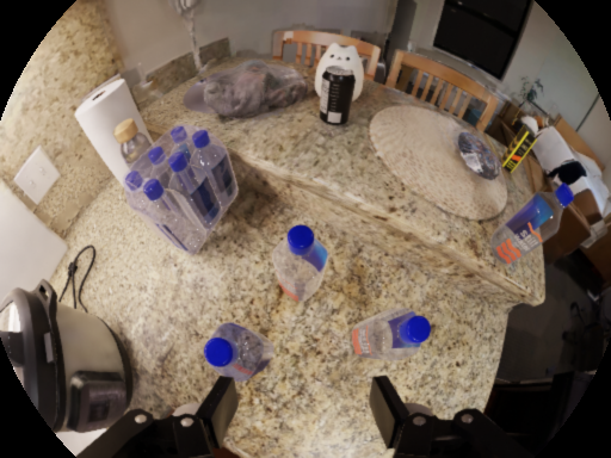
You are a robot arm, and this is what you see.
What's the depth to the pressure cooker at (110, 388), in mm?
184 mm
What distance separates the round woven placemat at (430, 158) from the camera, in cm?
40.2 cm
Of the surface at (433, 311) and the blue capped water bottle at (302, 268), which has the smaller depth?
The blue capped water bottle at (302, 268)
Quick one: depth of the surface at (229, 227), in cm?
44.6 cm
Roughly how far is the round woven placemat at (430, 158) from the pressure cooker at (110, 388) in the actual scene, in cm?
72.0 cm
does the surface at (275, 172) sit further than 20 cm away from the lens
Yes
